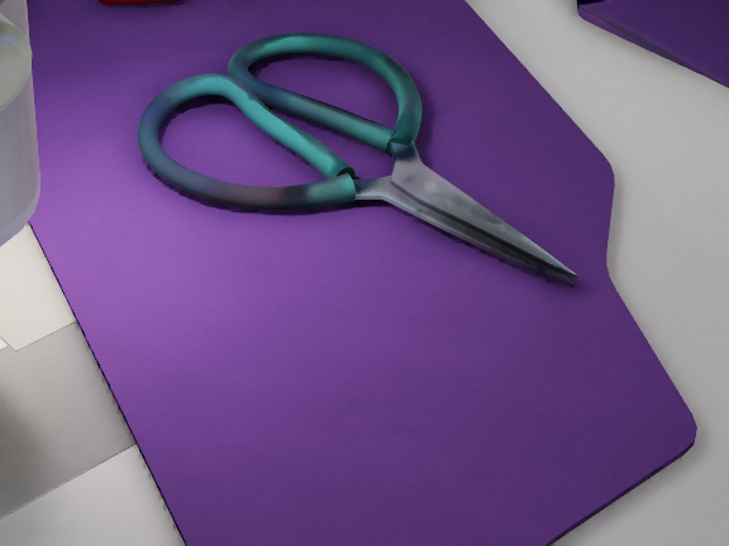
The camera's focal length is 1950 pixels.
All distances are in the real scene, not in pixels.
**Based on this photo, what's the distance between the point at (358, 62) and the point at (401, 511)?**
That's roughly 23.9 centimetres.

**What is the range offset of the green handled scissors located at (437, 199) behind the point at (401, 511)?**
Around 10.6 centimetres, I think.

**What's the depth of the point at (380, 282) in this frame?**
About 68.7 centimetres.

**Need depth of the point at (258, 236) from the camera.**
70.7 centimetres from the camera.

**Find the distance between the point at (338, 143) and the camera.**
Somewhere near 74.8 centimetres.

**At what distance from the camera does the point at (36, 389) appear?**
I'd estimate 65.2 centimetres.

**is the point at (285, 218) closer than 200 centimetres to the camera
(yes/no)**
yes

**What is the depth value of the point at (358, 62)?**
I'd estimate 78.5 centimetres.

